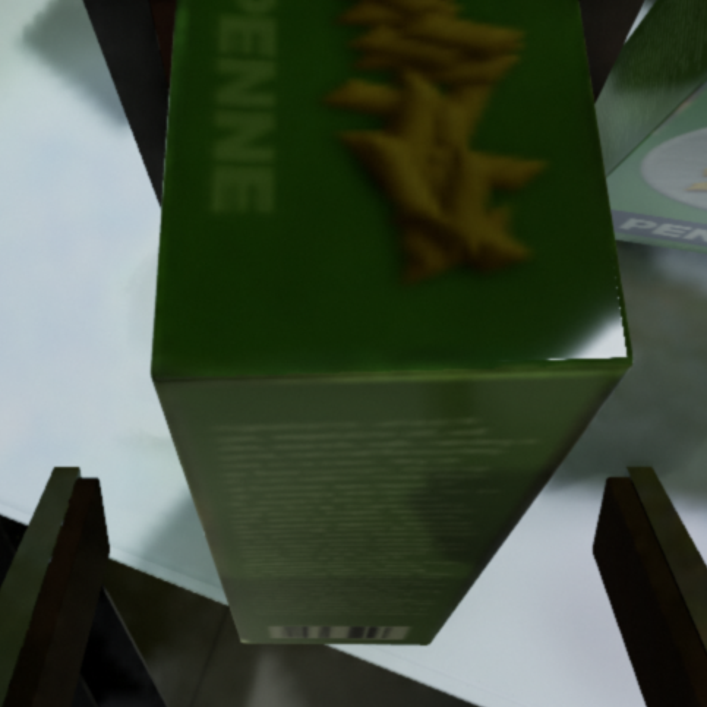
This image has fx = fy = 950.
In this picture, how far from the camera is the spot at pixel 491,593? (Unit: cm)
32.6 cm
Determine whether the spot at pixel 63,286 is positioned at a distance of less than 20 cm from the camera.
no
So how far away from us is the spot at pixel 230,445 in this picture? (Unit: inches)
3.3 in
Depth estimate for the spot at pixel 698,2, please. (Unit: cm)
21.9 cm
